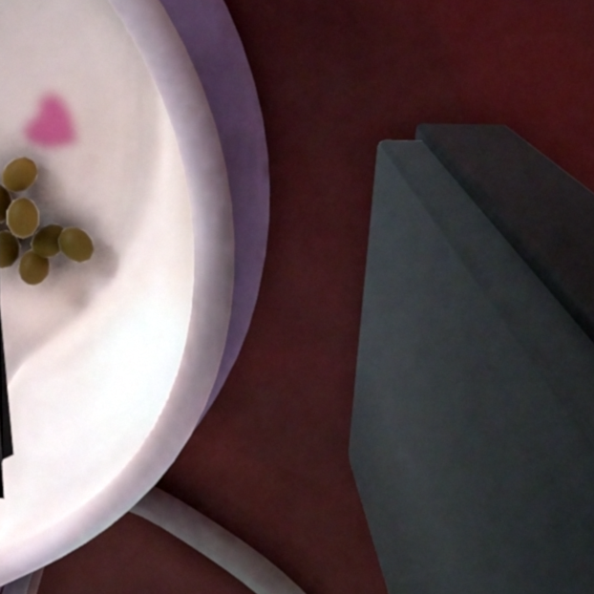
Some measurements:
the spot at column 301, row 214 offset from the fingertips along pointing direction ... 4.4 cm.
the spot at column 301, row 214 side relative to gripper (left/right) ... Right.
